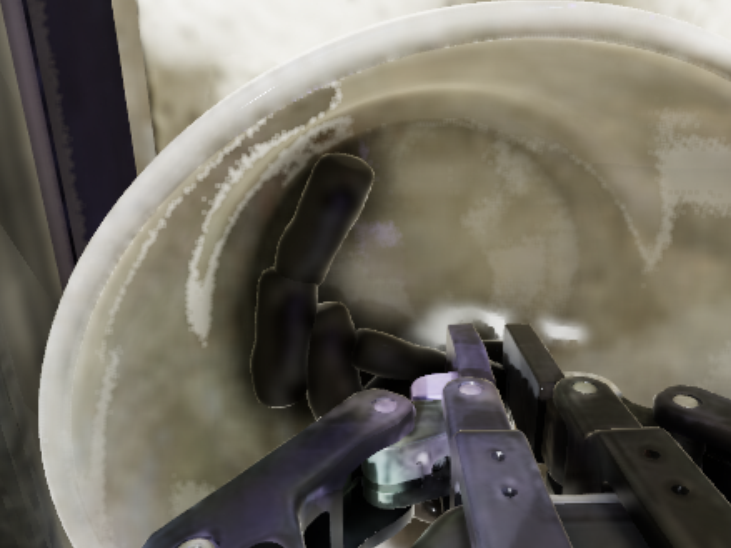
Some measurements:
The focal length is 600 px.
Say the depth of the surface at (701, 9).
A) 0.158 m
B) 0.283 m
A)

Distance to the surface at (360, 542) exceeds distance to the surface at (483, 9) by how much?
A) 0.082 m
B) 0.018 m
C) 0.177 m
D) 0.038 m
D)

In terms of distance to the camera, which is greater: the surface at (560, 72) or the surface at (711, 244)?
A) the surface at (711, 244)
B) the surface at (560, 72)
A)

